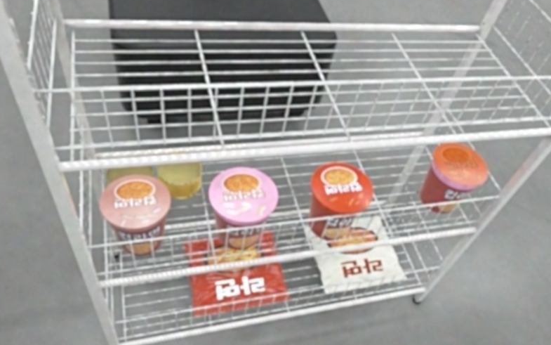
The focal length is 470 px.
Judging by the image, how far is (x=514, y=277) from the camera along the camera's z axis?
3.927 ft

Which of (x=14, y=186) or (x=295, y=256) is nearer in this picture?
(x=295, y=256)

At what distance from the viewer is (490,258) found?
48.42 inches

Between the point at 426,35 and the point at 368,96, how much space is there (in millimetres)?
544

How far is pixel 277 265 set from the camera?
3.355 ft

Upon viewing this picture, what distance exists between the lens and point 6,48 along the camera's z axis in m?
0.389

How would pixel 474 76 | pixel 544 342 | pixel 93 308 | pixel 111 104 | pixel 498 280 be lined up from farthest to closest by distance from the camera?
1. pixel 474 76
2. pixel 111 104
3. pixel 498 280
4. pixel 544 342
5. pixel 93 308

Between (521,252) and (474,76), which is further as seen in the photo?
(474,76)

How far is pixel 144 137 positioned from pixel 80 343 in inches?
23.34

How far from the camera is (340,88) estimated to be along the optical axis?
1624 millimetres

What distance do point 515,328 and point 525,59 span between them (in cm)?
128.9

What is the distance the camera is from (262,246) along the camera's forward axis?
1.047 metres

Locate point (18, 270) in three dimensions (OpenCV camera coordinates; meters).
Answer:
(-0.554, 0.214, 1.049)

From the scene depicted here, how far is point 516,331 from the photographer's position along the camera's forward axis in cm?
109.4

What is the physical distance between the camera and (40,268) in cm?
105.8

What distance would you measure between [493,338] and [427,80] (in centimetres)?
81.5

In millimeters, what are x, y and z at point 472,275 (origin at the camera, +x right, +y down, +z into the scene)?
(517, 270, 1185)
